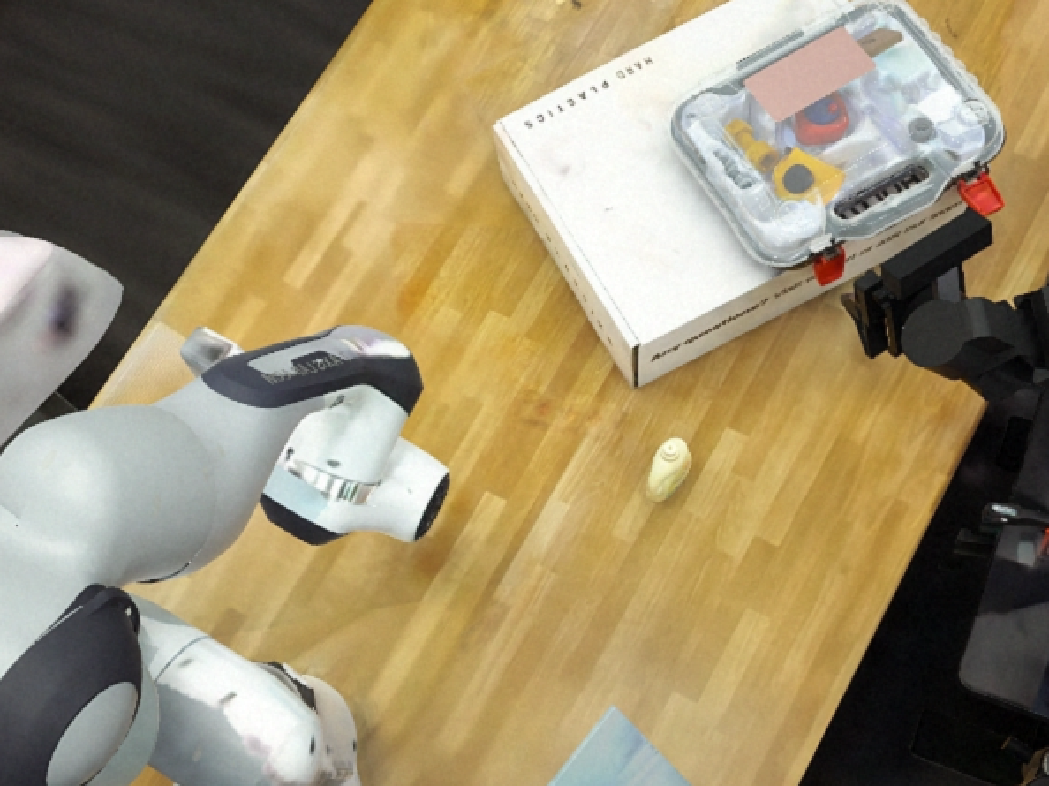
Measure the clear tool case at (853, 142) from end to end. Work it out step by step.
Actual span: about 27.9 cm
Edges: (722, 214), (974, 77)
Span in pixels = sqrt((974 - 722)^2 + (214 - 77)^2) = 287 px
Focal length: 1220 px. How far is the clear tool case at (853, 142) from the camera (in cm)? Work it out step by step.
Distance = focal length * actual span / span in pixels = 1220 * 27.9 / 287 = 118.6 cm
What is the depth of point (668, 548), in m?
1.297
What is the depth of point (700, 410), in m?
1.345
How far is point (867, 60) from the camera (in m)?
1.244
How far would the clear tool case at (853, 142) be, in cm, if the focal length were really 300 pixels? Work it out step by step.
Distance = focal length * actual span / span in pixels = 300 * 27.9 / 287 = 29.2 cm
